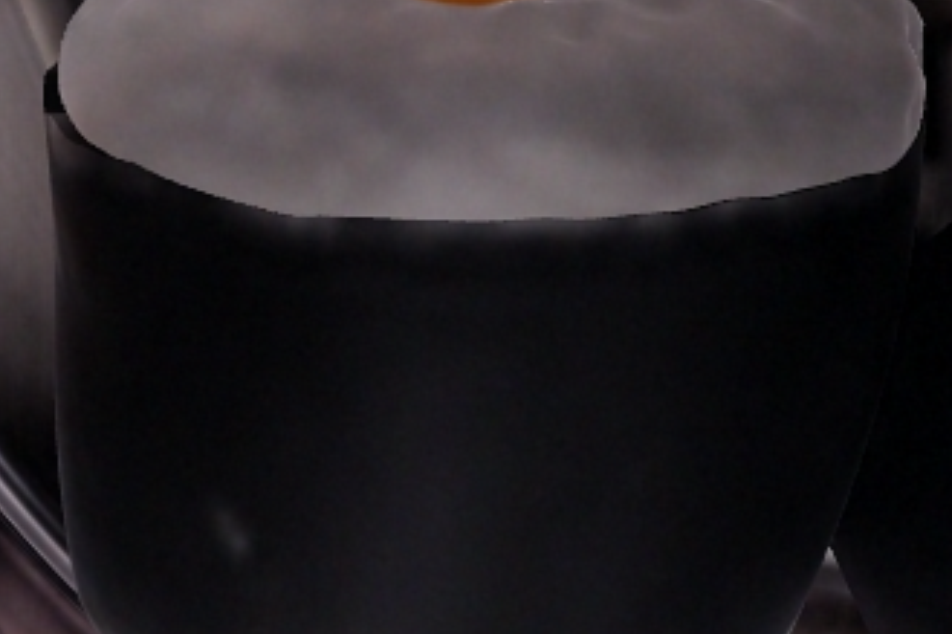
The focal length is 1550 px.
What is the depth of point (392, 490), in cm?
5.1
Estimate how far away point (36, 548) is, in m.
0.07
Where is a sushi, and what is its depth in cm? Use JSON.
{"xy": [348, 296], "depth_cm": 5.0}
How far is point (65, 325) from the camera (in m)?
0.06
